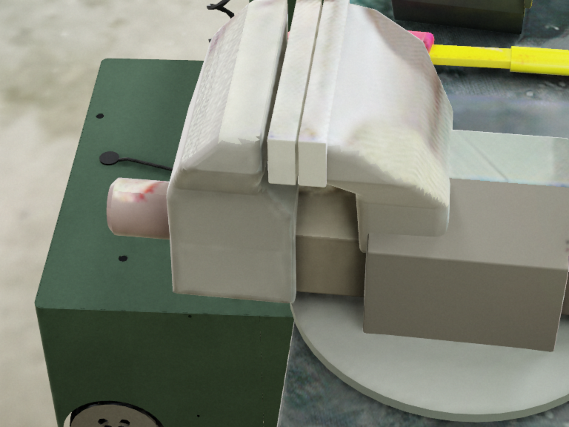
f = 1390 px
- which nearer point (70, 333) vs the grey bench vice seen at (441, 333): The grey bench vice seen at (441, 333).
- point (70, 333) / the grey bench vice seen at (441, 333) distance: 1.09 m.
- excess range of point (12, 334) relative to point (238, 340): 0.40 m.
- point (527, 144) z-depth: 0.73 m.
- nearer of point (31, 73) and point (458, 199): Point (458, 199).
